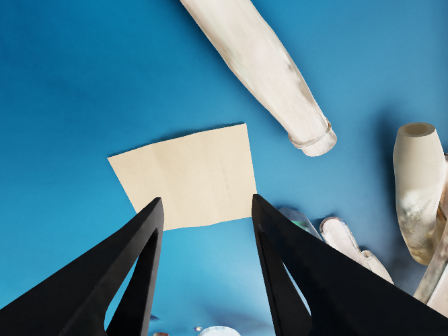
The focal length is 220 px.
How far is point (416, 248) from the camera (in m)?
0.178
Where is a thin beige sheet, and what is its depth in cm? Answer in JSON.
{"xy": [151, 173], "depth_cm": 16.0}
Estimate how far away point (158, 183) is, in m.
0.165
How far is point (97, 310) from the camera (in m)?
0.052
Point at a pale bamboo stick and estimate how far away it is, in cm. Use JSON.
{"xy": [275, 71], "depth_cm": 10.1}
